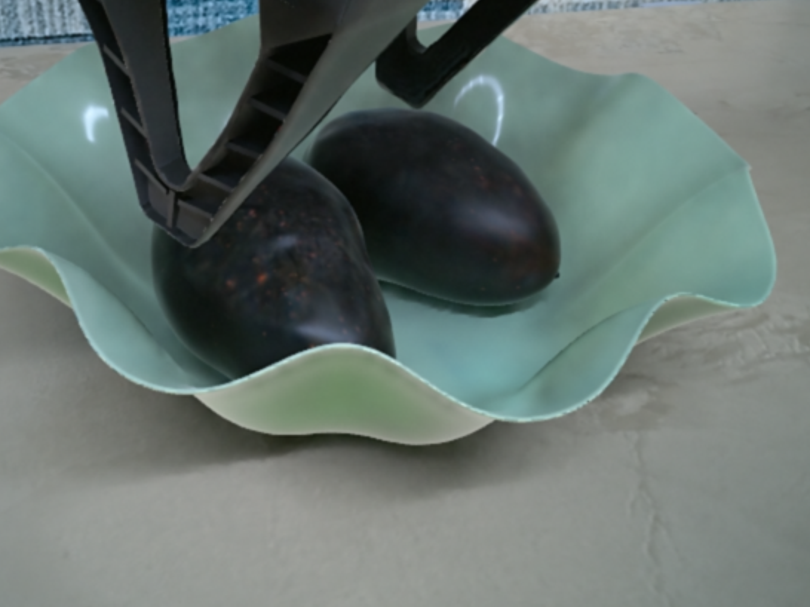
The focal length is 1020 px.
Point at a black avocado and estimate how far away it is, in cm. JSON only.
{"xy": [451, 210], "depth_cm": 30.6}
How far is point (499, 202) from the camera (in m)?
0.305
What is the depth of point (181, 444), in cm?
27.7
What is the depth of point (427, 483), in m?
0.269
